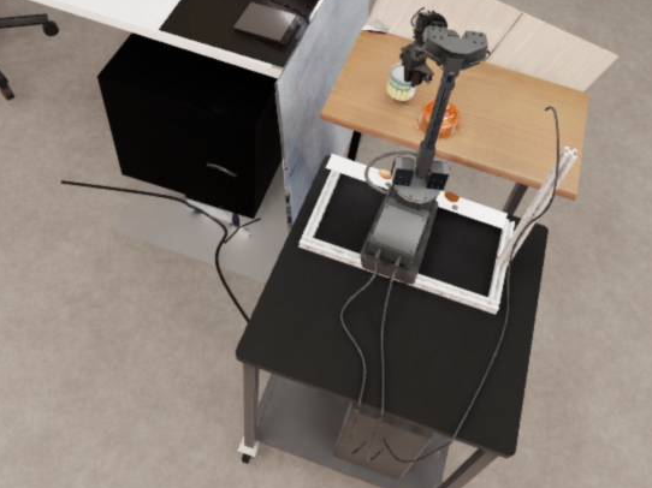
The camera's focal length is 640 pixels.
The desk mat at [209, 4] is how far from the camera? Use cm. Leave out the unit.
158
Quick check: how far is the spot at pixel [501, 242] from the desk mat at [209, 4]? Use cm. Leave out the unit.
93
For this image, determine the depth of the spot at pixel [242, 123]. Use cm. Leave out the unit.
175
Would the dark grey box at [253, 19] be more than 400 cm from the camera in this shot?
no
